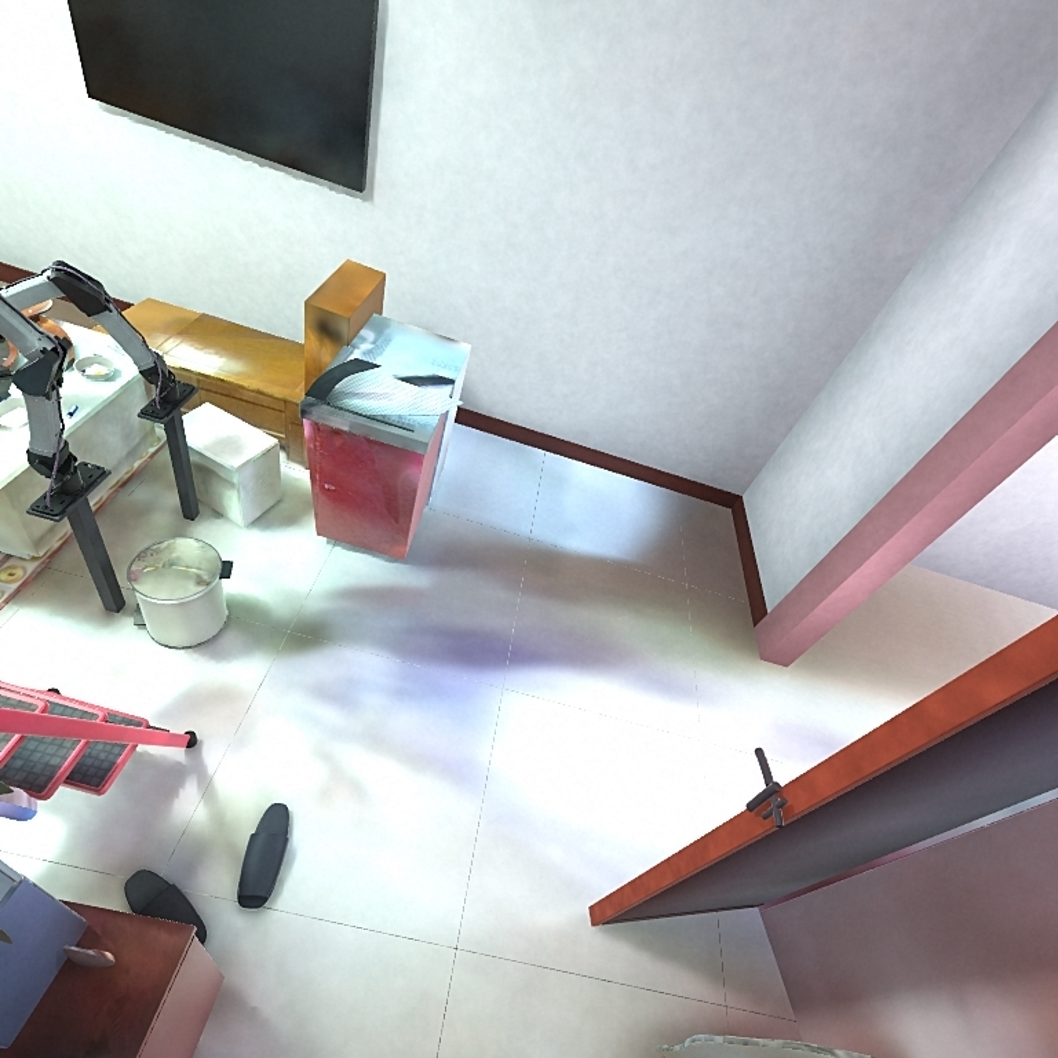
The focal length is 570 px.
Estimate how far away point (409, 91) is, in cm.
215.7
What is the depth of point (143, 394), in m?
2.080
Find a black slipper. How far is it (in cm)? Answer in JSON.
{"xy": [273, 846], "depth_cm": 154.7}
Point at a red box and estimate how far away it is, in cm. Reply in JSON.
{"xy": [346, 503], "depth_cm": 216.2}
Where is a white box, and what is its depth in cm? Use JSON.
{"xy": [208, 423], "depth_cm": 216.8}
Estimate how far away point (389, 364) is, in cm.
212.7
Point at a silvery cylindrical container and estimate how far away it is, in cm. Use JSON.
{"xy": [170, 612], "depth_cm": 175.3}
